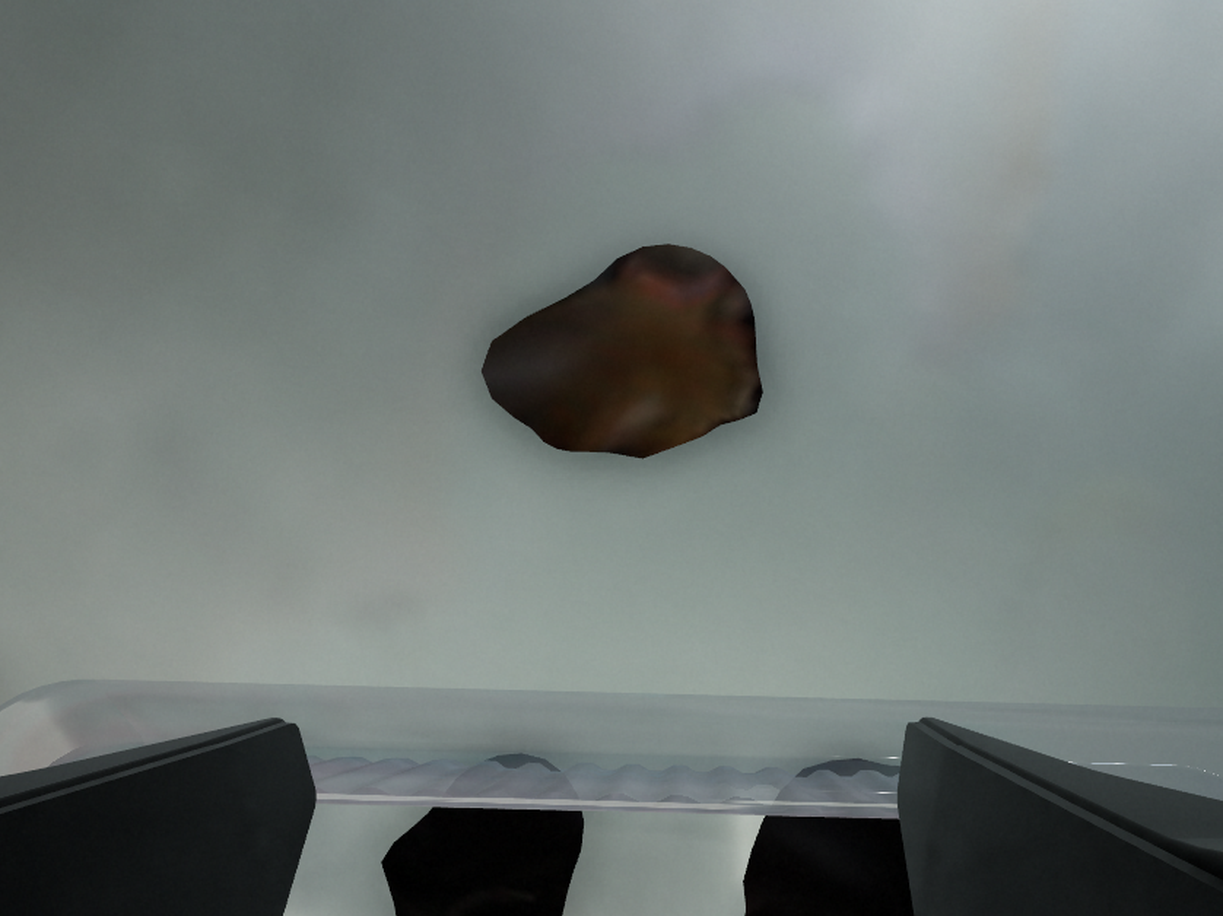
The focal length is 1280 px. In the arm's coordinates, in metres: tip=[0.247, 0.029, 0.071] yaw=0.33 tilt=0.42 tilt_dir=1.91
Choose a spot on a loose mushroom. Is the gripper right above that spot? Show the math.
Loose mushroom: pixel (485, 889)
Where the gripper would land: (639, 561)
Gap right in the image ~ -0.023 m
Gap up in the image ~ -0.044 m
Image right, in the arm's axes = (cos(yaw), sin(yaw)) = (cos(0.33), sin(0.33)) = (0.946, 0.324)
Image up, in the arm's axes = (-sin(yaw), cos(yaw)) = (-0.324, 0.946)
Move = gap right * image right + gap up * image up = -0.023 * (0.946, 0.324) + (-0.044) * (-0.324, 0.946) = (-0.008, -0.049) m
New position = tip + move = (0.247, 0.029) + (-0.008, -0.049) = (0.239, -0.020) m
Distance to move = sqrt((-0.008)**2 + (-0.049)**2) = 0.050 m
Lined up (within 0.02 m)? 0.050 >= 0.02, so no
